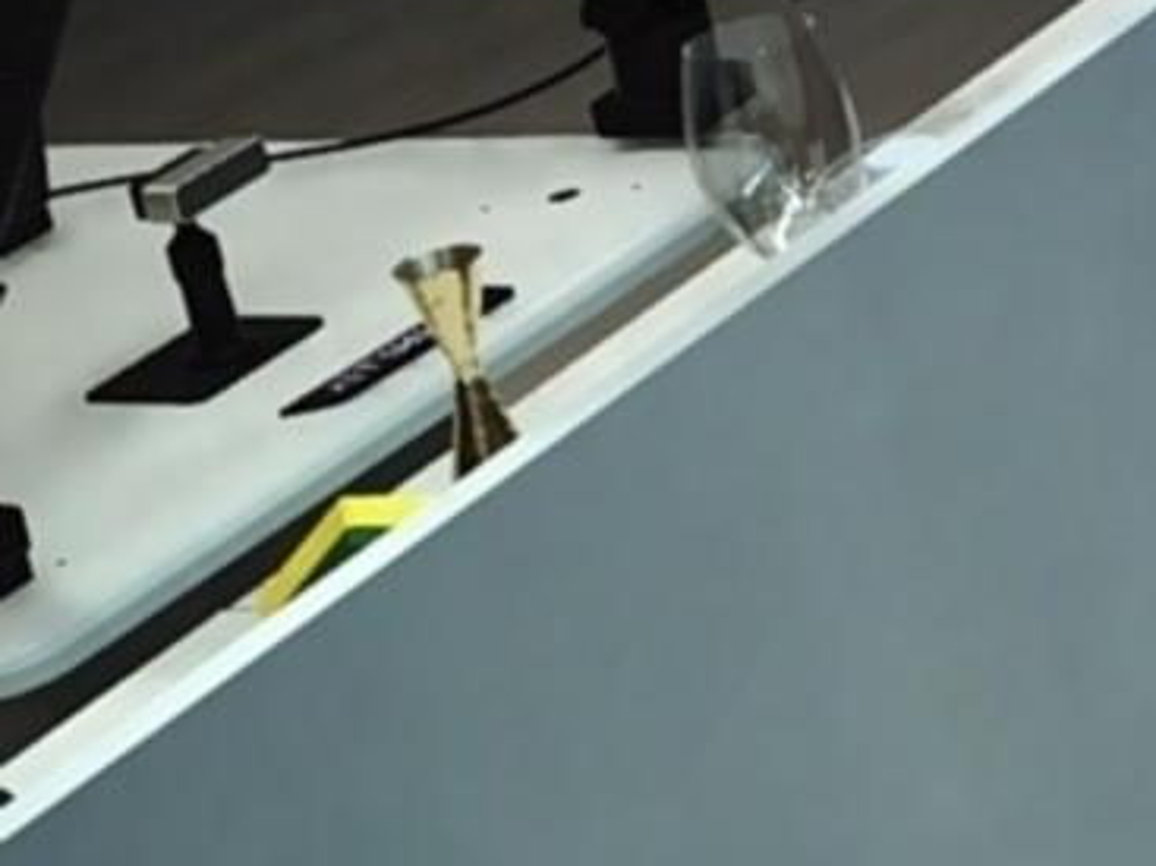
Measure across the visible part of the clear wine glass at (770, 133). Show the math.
Physical span ≈ 7.9 cm
Edges: (689, 160), (853, 106)
Span in the image = √((853 - 689)² + (160 - 106)²) = 173 px
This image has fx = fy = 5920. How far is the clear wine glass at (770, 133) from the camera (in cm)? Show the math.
Distance = focal length × physical span / span in the image = 5920 × 7.9 / 173 = 270.3 cm
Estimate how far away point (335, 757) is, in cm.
174.0
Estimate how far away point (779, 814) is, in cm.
192.6
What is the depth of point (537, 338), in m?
3.10
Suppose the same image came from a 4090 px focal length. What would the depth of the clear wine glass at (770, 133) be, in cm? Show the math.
Distance = focal length × physical span / span in the image = 4090 × 7.9 / 173 = 186.8 cm
